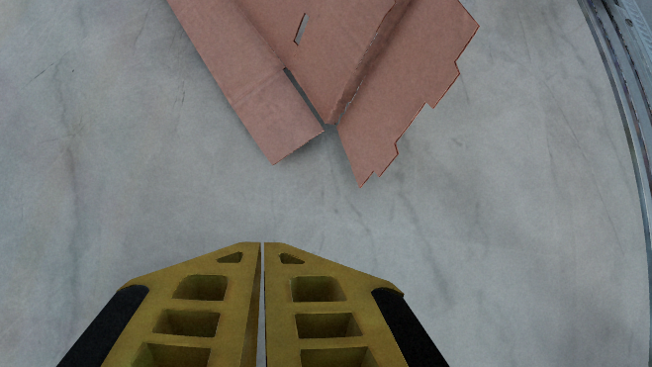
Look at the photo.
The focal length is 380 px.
Query: How far to the left or right of where the gripper is pointing is point column 559, row 74 (millimeters)? Tell me briefly.
Result: 227 millimetres right, approximately.
Query: How far to the left or right of where the gripper is pointing is point column 108, row 287 (millimeters)? Tell me briefly.
Result: 81 millimetres left, approximately.
Query: Forward distance along the gripper's pointing direction, fingertips to point column 559, row 74 (millimeters)? Tell me briefly.
Result: Something like 170 millimetres.
Query: Looking through the gripper camera, what's the vertical distance between the gripper's aim line and point column 559, row 74 (millimeters)? Answer in a sentence.
Result: Move 6 millimetres up.
Query: Up or down, and how much, to bring the fingers in line with point column 108, row 287 in the wrist camera picture (millimeters)? Tell me briefly.
Result: Target offset 70 millimetres down.
